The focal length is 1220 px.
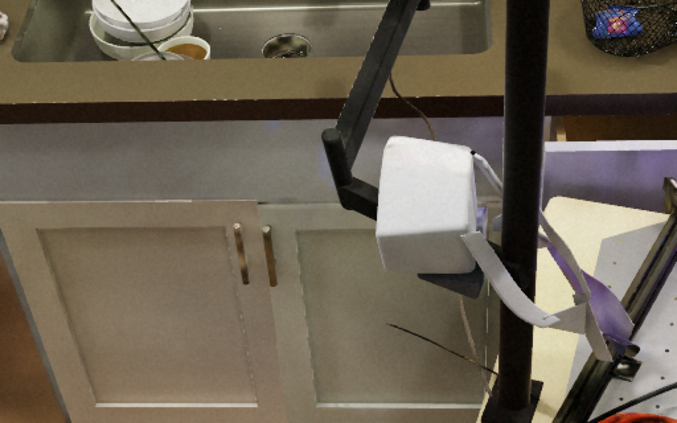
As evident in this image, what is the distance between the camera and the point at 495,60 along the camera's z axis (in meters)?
1.75

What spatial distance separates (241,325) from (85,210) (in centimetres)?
35.9

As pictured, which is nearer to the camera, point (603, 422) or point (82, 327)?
point (603, 422)

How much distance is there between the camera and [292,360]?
2147 mm

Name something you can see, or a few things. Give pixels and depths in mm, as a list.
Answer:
- white rounded box [425, 225]: 1153 mm

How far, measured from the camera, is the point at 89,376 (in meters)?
2.22

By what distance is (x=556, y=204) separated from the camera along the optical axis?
1.61 metres

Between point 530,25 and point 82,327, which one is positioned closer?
point 530,25

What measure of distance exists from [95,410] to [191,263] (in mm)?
457

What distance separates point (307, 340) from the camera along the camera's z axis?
210.6 centimetres

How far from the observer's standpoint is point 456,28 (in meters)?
2.12

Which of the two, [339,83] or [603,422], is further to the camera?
[339,83]

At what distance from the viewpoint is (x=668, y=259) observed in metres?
1.47

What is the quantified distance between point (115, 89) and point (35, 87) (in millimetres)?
120

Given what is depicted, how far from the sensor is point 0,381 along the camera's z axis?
7.351 ft

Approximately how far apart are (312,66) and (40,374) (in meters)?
0.85

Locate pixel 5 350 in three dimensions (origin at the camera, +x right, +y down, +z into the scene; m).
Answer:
(-0.592, 0.248, 2.175)

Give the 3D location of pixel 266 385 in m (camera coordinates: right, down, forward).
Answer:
(-0.130, 0.313, 2.202)
